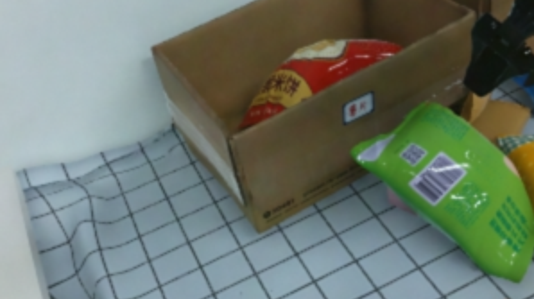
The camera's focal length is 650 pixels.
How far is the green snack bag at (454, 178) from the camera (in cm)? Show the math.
Real span: about 16.9 cm
Edge pixels: (396, 128), (533, 247)
Apparent span = sqrt((533 - 396)^2 + (247 - 128)^2) = 181 px
Depth = focal length * real span / apparent span = 650 * 16.9 / 181 = 60.7 cm
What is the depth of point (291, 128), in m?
0.634
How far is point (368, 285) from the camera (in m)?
0.632
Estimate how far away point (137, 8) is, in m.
0.761
